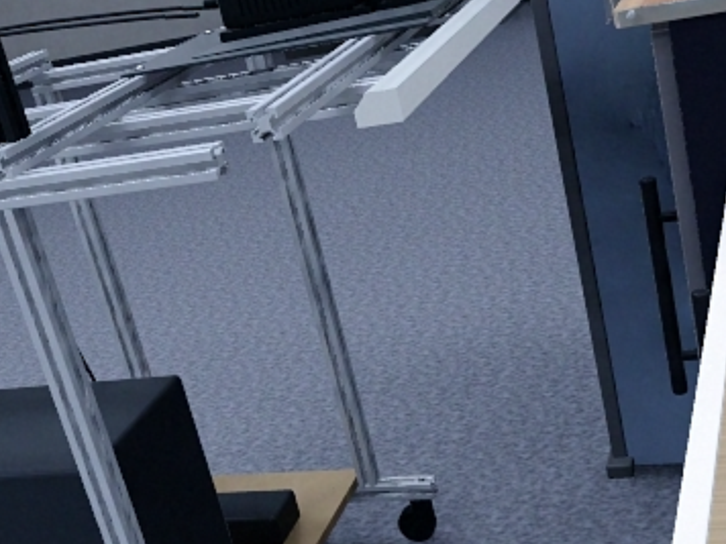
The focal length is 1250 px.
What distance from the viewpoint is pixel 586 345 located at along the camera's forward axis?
69.66 inches

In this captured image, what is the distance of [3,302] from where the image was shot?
263.0 cm

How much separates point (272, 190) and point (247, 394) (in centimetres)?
116.6

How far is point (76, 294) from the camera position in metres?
2.57

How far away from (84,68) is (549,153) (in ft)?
5.29

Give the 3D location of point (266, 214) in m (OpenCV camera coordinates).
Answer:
(-0.216, -0.127, 2.800)

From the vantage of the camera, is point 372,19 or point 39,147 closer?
point 39,147

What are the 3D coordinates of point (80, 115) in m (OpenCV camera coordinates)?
(-0.201, -0.112, 0.900)

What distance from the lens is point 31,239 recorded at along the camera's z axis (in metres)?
0.86

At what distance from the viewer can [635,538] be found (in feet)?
4.25

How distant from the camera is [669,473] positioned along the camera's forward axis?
4.586 ft

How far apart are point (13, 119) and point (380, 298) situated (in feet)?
4.41

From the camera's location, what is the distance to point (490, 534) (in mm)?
1368

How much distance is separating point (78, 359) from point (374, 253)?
1507 mm

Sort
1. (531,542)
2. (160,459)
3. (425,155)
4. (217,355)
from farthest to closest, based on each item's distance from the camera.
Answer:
(425,155), (217,355), (531,542), (160,459)

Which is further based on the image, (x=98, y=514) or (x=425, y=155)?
(x=425, y=155)

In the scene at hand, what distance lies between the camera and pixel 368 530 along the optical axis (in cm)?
143.7
